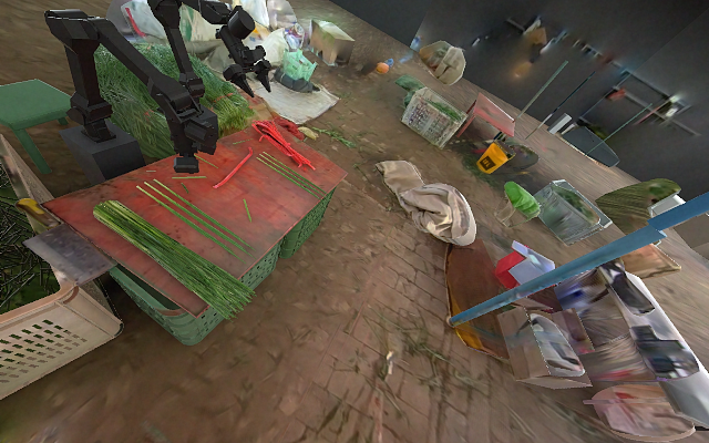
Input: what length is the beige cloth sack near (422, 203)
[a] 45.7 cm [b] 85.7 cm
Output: b
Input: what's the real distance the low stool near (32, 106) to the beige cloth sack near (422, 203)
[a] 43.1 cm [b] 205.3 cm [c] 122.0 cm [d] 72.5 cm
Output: b
